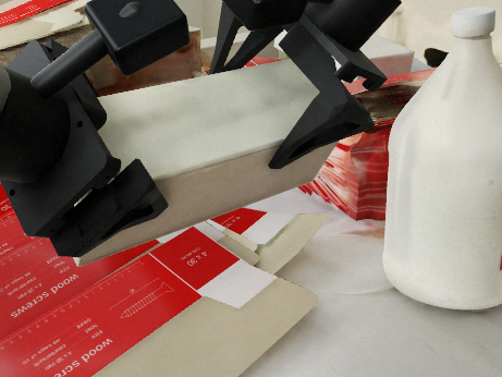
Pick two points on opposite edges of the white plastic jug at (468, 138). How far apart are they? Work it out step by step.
Actual size ≈ 28.3 cm
Opposite edges: (437, 305), (488, 33)
Size in the image = √((488 − 437)² + (305 − 33)²) = 277 px
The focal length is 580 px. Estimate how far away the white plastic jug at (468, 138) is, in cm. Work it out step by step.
Distance = focal length × actual size ÷ size in the image = 580 × 28.3 ÷ 277 = 59.3 cm
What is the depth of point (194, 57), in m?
1.125
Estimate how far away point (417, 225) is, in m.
0.593
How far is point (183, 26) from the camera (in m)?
0.296
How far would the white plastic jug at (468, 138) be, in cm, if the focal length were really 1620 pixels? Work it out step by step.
Distance = focal length × actual size ÷ size in the image = 1620 × 28.3 ÷ 277 = 165.5 cm
